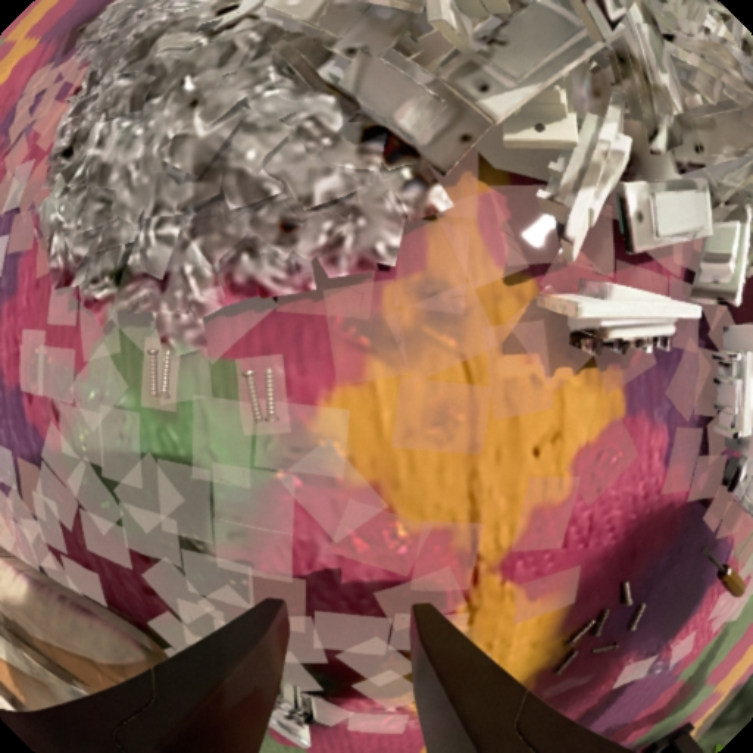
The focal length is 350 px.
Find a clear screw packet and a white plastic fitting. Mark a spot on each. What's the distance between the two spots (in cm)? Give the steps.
Clear screw packet: pixel (259, 416), depth: about 9.7 cm
White plastic fitting: pixel (603, 312), depth: about 7.8 cm
Offset across the image: about 9.8 cm
Depth offset = 9.7 - 7.8 = 1.9 cm
Total distance = sqrt(offset across the image^2 + depth offset^2) = sqrt(9.8^2 + 1.9^2) = 10.0 cm
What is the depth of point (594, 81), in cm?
7.3
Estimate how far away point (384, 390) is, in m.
0.102
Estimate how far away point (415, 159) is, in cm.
8.8
